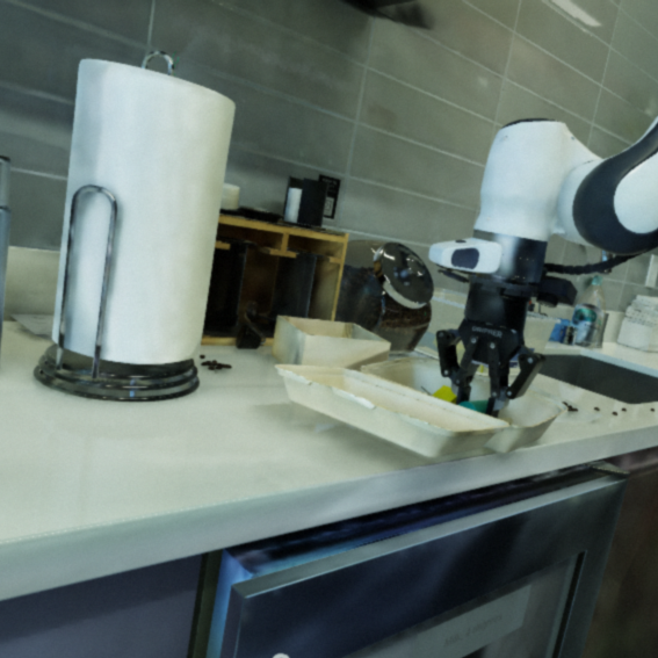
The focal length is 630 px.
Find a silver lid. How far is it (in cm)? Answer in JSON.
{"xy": [400, 264], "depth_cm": 109.0}
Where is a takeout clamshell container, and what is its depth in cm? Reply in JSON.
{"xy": [410, 409], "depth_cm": 70.1}
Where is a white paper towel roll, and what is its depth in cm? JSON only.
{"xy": [166, 286], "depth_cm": 62.9}
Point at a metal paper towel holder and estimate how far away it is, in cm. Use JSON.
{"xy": [64, 358], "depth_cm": 64.8}
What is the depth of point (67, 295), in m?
0.608
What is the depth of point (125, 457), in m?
0.502
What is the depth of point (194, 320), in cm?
66.9
